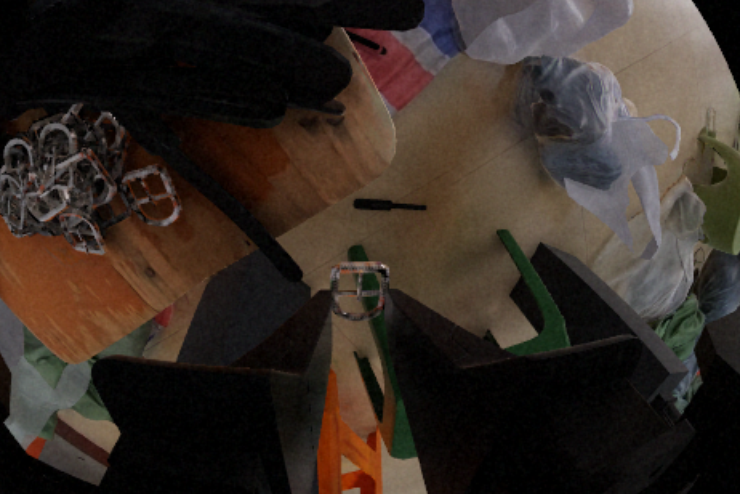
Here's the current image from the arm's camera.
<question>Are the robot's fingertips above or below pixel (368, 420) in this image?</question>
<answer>above</answer>
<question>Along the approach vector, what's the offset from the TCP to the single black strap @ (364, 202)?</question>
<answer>42.2cm</answer>
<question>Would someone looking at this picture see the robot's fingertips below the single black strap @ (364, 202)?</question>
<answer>yes</answer>
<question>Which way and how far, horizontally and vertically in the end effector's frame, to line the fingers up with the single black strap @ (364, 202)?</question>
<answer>right by 4.6cm; down by 6.1cm</answer>
